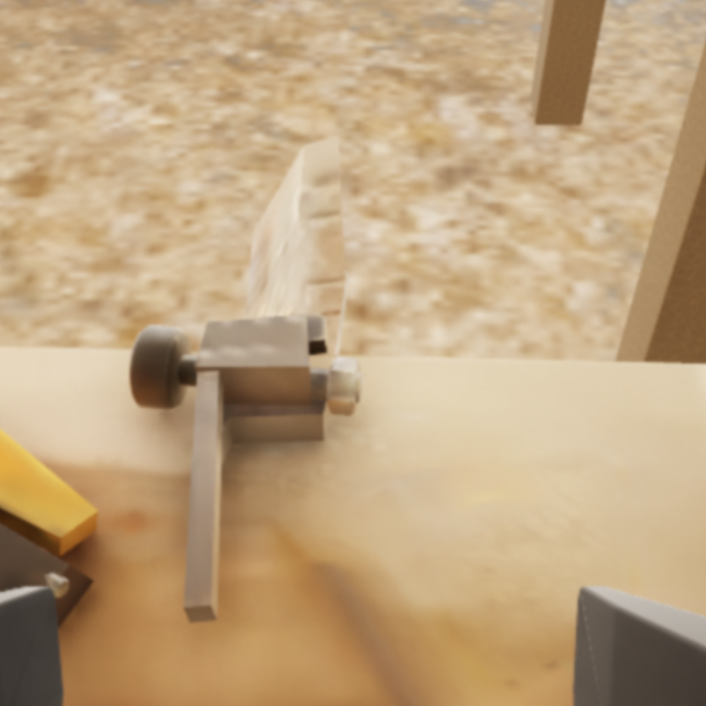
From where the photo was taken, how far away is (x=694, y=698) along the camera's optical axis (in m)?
0.07

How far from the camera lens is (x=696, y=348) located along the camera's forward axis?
847mm

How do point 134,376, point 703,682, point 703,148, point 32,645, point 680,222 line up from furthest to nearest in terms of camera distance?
point 680,222
point 703,148
point 134,376
point 32,645
point 703,682

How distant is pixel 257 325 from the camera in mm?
263

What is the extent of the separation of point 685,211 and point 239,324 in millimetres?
566

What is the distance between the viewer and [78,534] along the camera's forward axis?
0.25m

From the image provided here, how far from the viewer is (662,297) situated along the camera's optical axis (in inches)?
31.80

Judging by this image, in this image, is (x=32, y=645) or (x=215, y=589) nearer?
(x=32, y=645)

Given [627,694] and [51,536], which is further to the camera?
[51,536]

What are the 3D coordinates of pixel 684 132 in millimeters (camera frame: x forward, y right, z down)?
(759, 242, -161)

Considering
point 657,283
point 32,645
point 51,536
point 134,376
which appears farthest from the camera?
point 657,283

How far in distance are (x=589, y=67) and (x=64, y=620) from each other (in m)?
1.36

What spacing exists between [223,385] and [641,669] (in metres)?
0.19

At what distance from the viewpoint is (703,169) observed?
0.71 m

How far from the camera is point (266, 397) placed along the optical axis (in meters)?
0.27

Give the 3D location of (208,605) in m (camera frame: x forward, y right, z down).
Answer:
(0.215, -0.030, 0.051)

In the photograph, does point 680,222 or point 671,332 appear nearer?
point 680,222

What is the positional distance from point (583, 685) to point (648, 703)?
0.079ft

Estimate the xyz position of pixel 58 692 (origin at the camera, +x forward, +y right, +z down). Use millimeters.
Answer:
(110, -31, 35)

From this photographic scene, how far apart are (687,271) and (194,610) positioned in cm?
64.4

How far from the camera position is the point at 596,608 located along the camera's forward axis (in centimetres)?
9.8

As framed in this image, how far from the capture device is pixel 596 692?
0.10 metres
